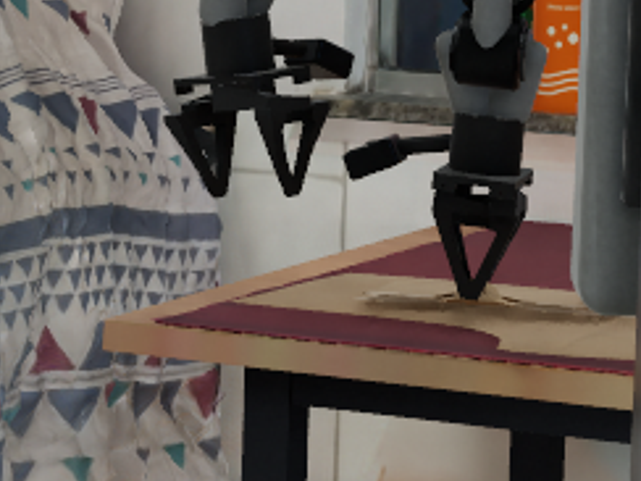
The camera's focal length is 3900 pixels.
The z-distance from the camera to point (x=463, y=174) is 3.02 m.
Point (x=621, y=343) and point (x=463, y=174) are 0.18 m apart.
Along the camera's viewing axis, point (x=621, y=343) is 2.95 m out.
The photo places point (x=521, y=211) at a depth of 3.04 m.
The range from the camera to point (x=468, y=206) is 3.03 m.
